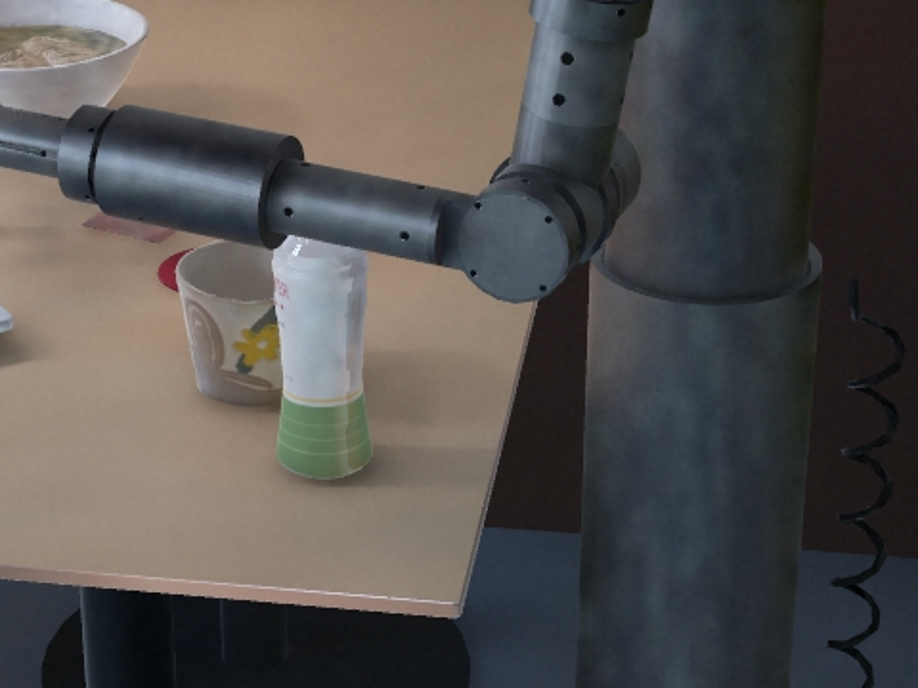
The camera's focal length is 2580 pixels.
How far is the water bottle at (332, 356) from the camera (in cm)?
169.9
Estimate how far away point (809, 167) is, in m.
1.695
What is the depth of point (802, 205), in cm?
169.9
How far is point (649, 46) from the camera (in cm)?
164.6
